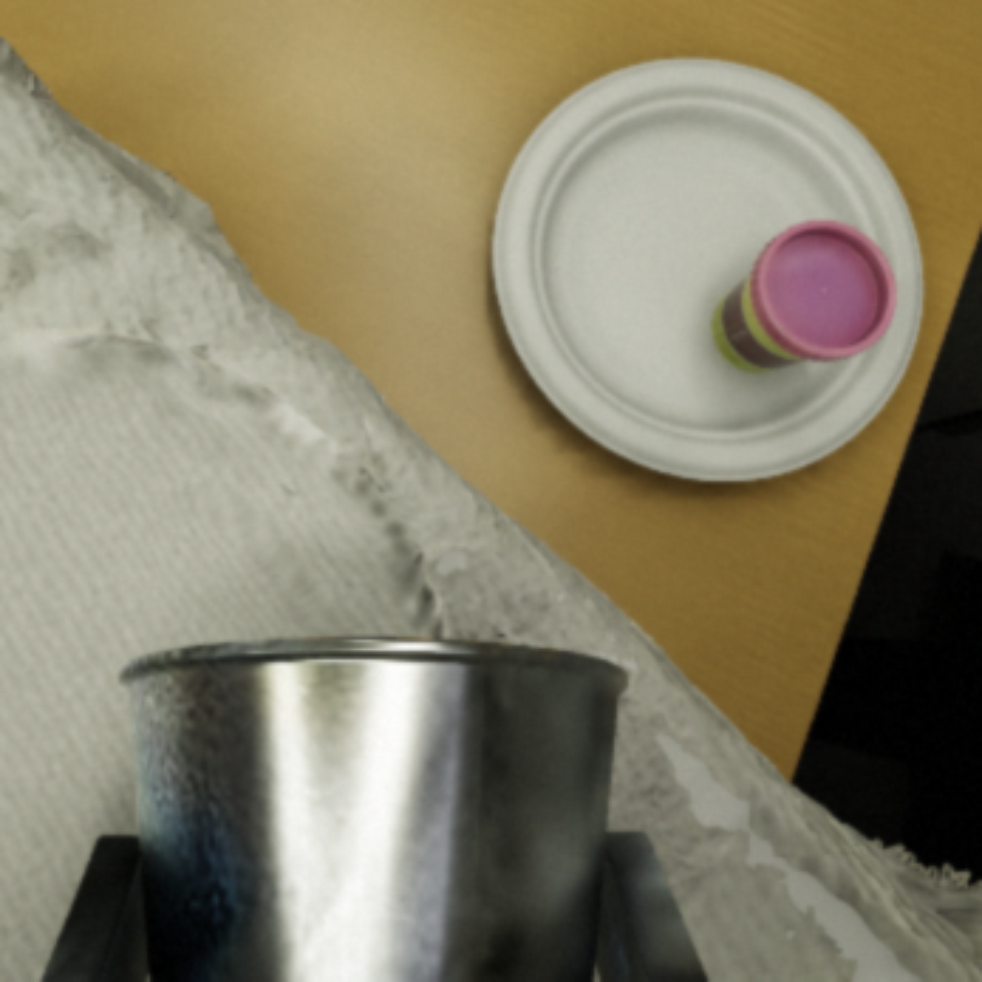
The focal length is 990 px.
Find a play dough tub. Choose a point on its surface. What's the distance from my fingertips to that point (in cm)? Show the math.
Where the fingertips would meet: pixel (370, 860), depth ~ 15.6 cm
Play dough tub: pixel (757, 352), depth ~ 37.4 cm
Forward = object depth - fingertip depth = 37.4 - 15.6 = 21.8 cm
Right of the fingertips ~ 14.9 cm
Down from the fingertips ~ -9.9 cm
Straight-line distance = sqrt(forward**2 + right**2 + down**2) = sqrt(21.8**2 + 14.9**2 + (-9.9)**2) = 28.2 cm
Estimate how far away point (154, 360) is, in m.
0.216
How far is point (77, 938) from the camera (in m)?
0.126
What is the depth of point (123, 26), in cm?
40.7
